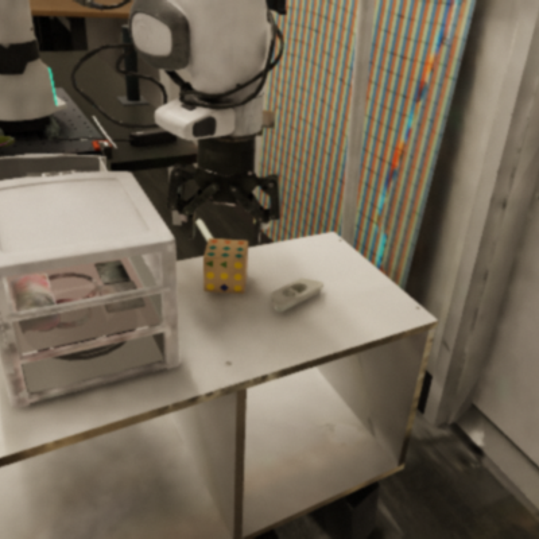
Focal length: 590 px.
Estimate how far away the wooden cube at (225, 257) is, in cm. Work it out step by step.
Actual size ≈ 7.7 cm
Opposite edges: (225, 239), (225, 292)
Apparent size = 292 - 239 = 53 px
Distance = focal length × actual size / apparent size = 590 × 7.7 / 53 = 85.7 cm
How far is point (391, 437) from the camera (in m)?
1.009
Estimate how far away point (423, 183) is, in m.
1.569
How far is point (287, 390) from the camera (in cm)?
113.7
